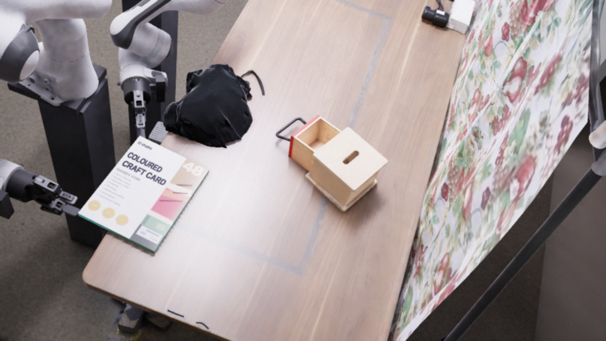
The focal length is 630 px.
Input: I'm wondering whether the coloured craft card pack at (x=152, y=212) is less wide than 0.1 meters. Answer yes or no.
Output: no
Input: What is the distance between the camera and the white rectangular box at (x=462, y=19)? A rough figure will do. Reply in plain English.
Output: The white rectangular box at (x=462, y=19) has a depth from the camera of 2.2 meters.
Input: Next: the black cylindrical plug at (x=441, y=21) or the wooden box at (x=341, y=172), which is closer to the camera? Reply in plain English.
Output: In the depth comparison of the black cylindrical plug at (x=441, y=21) and the wooden box at (x=341, y=172), the closer one is the wooden box.
